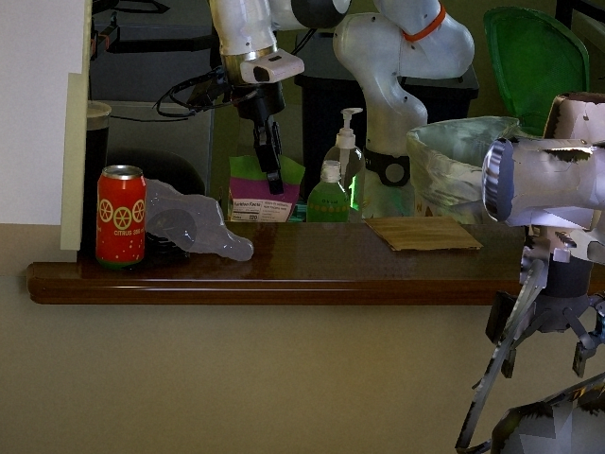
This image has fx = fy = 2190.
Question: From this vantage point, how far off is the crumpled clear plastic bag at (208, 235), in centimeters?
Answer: 302 cm

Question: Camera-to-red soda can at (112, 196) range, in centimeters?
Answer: 295 cm

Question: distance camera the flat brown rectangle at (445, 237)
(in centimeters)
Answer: 319 cm

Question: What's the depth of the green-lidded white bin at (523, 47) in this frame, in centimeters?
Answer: 359 cm

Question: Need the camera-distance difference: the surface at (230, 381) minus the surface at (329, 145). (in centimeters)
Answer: -118 cm

